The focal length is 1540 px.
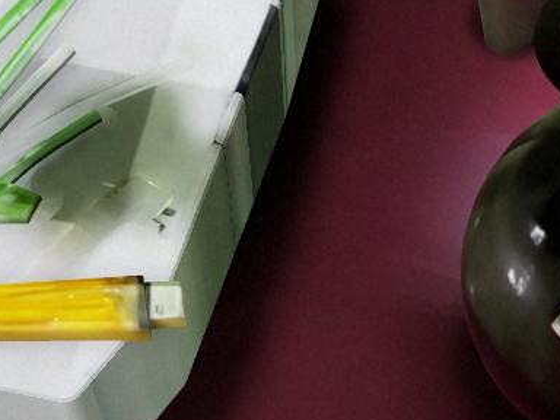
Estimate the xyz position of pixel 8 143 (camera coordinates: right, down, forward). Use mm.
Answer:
(-118, -29, 674)

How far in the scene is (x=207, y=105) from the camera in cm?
68.1

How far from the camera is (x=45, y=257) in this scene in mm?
642

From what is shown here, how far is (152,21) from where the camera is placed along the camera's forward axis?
27.82 inches

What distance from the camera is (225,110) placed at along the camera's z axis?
0.679 m

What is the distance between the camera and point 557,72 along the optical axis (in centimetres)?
64.7

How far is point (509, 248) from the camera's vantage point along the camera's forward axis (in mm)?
732

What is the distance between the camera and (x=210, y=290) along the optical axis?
714 mm

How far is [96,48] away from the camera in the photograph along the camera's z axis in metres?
0.699

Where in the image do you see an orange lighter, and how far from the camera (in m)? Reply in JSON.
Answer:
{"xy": [111, 314], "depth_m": 0.614}

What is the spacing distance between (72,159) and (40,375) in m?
0.103

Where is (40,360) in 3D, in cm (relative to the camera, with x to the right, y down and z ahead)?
(-9.6, 6.1, 61.7)
